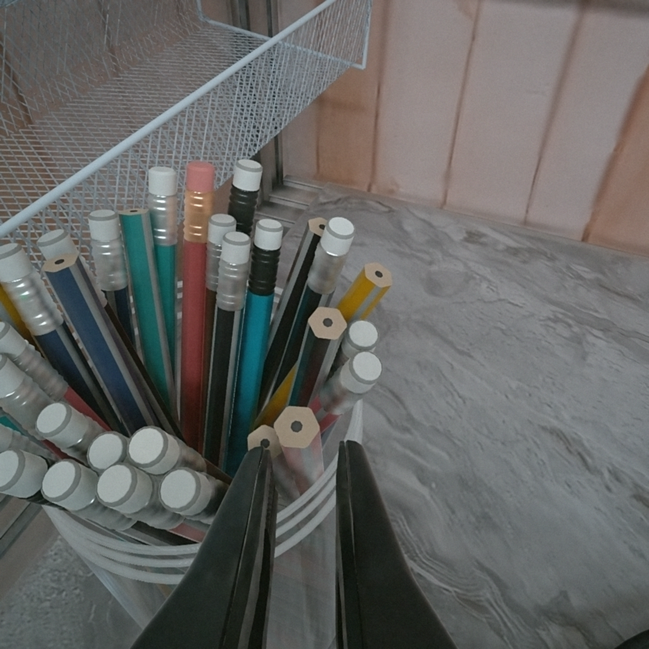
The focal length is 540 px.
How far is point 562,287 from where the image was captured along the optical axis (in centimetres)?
38.3

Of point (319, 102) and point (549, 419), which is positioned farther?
point (319, 102)

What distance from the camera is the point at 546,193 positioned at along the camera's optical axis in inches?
17.53

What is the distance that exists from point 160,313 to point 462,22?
0.354m

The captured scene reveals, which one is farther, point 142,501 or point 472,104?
point 472,104

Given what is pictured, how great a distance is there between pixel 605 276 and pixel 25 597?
1.315 ft

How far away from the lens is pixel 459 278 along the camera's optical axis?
0.388 meters

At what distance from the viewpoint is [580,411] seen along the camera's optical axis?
31.0cm

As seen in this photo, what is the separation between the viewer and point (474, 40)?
0.397 metres

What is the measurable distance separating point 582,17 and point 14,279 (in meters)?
0.397

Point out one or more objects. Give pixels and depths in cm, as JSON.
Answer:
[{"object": "pencil", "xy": [305, 438], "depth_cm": 9.1}]

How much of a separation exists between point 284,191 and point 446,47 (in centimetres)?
18.5

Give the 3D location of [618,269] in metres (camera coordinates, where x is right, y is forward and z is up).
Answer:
(0.216, 0.397, 0.040)

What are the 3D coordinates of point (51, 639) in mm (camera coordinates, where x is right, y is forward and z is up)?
(-115, 229, -133)

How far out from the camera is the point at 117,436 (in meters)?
0.093

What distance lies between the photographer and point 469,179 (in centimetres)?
46.4

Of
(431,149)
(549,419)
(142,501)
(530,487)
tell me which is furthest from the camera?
(431,149)

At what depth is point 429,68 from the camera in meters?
0.421
